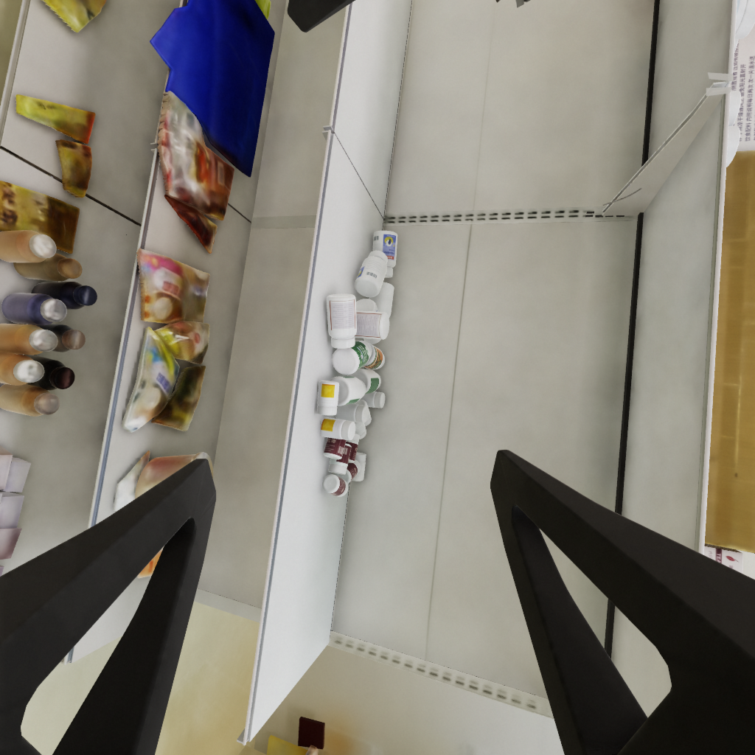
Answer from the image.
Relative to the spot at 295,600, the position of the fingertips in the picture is higher.
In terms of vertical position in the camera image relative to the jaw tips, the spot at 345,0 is further up.
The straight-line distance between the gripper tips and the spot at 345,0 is 26.7 centimeters.
